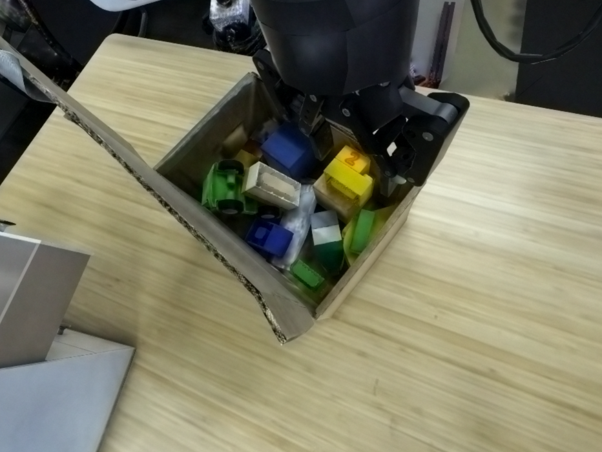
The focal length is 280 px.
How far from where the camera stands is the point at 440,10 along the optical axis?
1.988 ft

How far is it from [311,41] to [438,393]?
0.338 metres

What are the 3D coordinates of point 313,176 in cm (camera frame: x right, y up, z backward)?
(1.8, 6.8, -38.2)

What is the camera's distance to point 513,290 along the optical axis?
308 millimetres

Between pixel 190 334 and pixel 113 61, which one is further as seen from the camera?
pixel 113 61

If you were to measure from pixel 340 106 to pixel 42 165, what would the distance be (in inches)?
21.61

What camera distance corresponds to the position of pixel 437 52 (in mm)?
548

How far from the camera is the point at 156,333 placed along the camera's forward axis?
1.179ft

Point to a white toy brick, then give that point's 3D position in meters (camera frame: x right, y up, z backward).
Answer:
(262, 191), at (-0.042, 0.039, -0.310)

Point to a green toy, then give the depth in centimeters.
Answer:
[226, 188], 32.6 centimeters

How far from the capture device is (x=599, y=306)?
11.40 inches

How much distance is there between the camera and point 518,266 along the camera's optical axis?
313 millimetres

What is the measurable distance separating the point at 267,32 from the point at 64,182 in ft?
1.620

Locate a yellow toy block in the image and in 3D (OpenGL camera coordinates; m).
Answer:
[347,183], at (0.047, 0.042, -0.277)

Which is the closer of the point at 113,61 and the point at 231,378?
the point at 231,378

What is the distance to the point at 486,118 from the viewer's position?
0.373 metres

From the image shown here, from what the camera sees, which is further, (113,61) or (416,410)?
(113,61)

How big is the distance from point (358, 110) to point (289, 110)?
8.7cm

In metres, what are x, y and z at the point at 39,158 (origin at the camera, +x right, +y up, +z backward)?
(-0.438, 0.115, -0.481)

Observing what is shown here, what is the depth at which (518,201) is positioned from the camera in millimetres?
334

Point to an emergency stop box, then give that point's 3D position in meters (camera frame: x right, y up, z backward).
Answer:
(227,10), at (-0.157, 0.468, -0.600)
